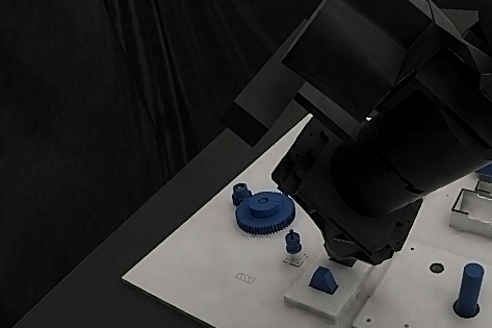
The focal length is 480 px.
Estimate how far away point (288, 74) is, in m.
0.271
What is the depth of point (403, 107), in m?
0.228
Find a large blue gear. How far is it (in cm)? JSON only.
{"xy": [246, 219], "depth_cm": 48.4}
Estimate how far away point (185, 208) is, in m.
0.555
